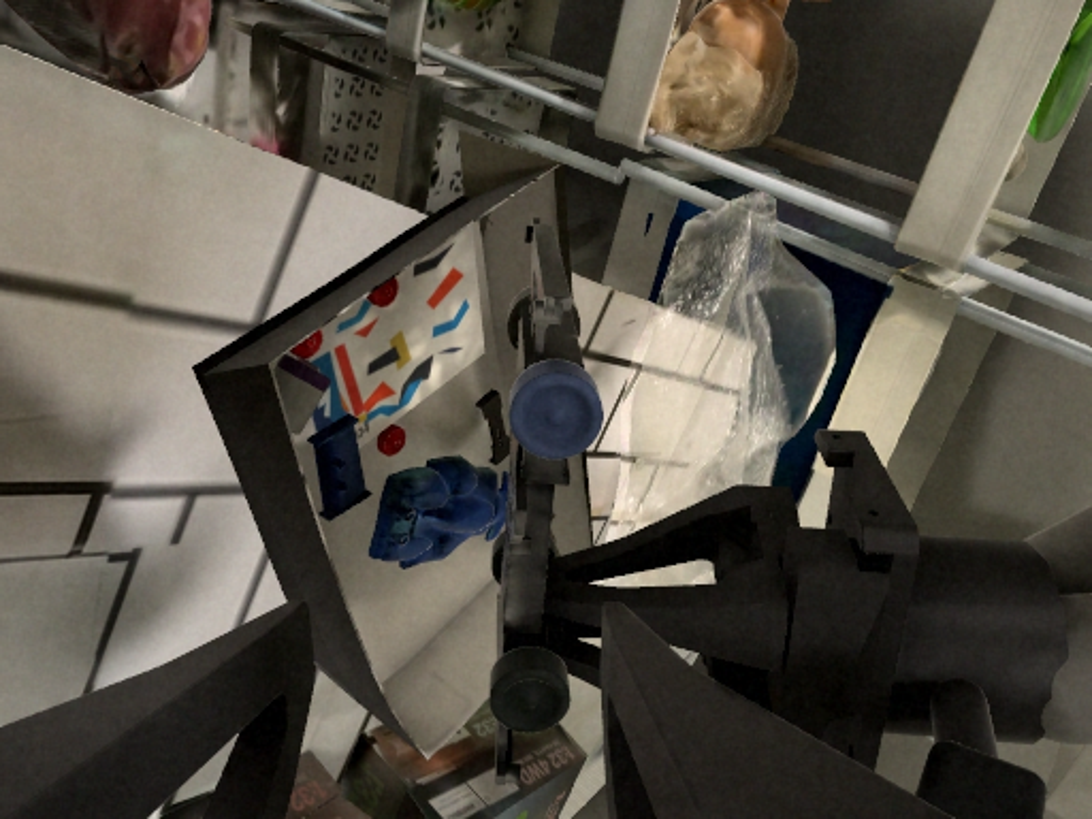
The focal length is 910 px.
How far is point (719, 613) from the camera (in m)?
0.233
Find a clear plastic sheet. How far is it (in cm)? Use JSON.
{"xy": [749, 382], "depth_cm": 68.4}
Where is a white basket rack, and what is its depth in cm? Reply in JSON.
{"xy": [683, 152], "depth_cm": 67.7}
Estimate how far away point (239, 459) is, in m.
0.340
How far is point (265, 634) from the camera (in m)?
0.116
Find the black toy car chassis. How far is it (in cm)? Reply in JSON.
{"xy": [517, 557], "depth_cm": 24.1}
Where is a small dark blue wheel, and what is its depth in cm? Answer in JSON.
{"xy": [553, 427], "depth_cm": 20.8}
